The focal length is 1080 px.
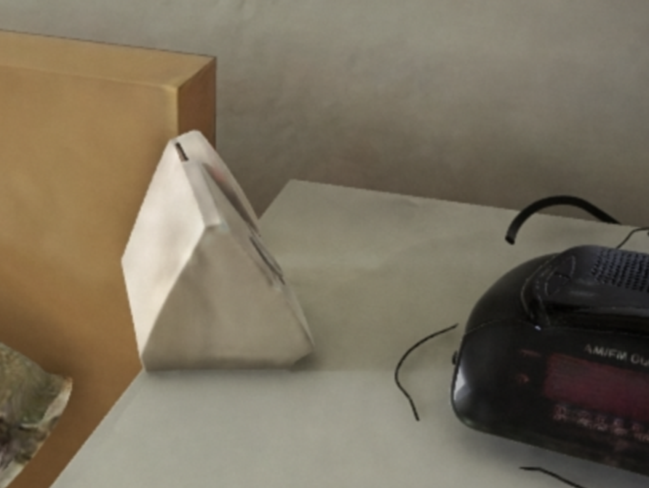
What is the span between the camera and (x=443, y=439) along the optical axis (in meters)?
0.410

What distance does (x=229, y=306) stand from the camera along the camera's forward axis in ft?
1.400

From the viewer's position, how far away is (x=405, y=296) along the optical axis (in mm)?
513

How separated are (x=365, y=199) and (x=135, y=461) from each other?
0.888ft

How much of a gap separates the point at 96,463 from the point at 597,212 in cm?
32.8

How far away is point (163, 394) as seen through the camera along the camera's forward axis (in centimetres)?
42.6

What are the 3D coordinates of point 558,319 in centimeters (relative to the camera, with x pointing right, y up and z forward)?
(8.4, -2.7, 40.0)

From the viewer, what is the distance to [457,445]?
1.336ft

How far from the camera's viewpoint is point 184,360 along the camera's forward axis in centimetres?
43.8

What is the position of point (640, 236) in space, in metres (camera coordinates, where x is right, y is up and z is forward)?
(0.166, 0.004, 0.589)

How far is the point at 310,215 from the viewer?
593 mm

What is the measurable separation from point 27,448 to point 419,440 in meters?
0.226

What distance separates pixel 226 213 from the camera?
423mm

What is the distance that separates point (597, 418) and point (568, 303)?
44 mm

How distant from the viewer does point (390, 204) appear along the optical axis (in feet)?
2.010

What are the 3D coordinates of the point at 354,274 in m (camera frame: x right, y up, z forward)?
(0.014, -0.015, 0.531)
